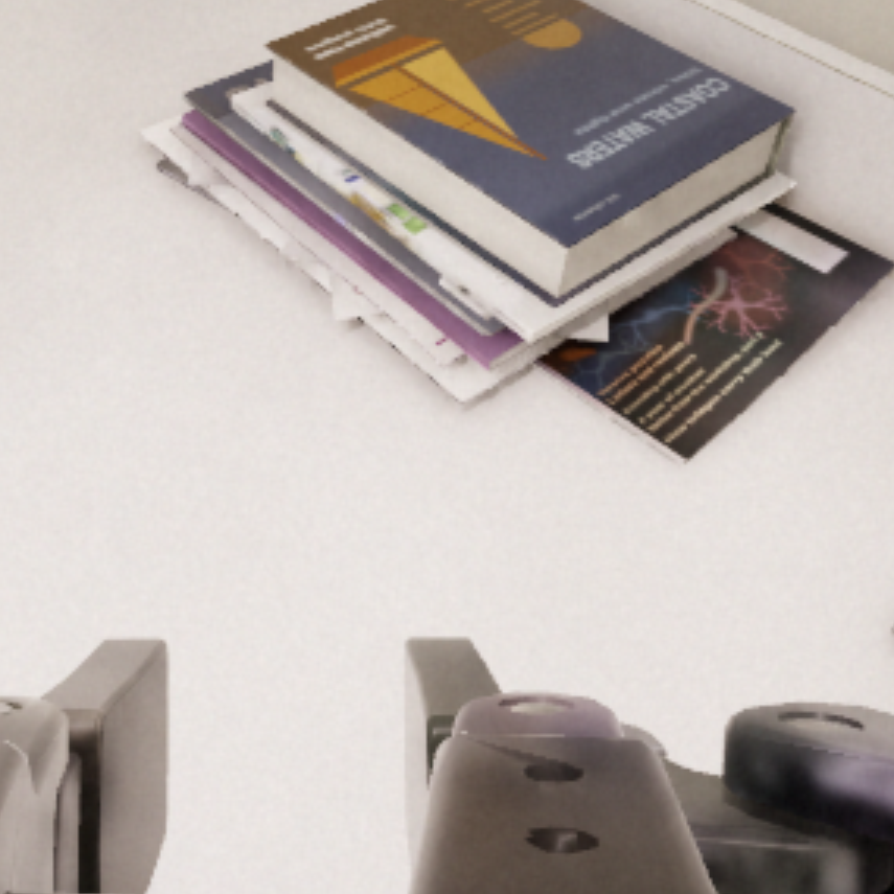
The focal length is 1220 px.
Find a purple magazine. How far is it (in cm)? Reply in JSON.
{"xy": [415, 296], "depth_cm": 64.8}
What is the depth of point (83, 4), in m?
0.924
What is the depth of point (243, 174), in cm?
73.2
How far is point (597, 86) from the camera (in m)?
0.694
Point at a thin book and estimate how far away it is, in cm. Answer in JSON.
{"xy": [406, 227], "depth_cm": 66.5}
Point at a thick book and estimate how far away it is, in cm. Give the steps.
Position in the image: (487, 130)
Opposite edges: (314, 25), (699, 221)
Size in the image = sqrt((699 - 314)**2 + (221 - 25)**2) = 432 px
True size ~ 25.4 cm
Distance = focal length * true size / size in the image = 1220 * 25.4 / 432 = 71.7 cm
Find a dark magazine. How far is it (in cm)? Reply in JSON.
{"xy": [729, 296], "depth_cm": 68.0}
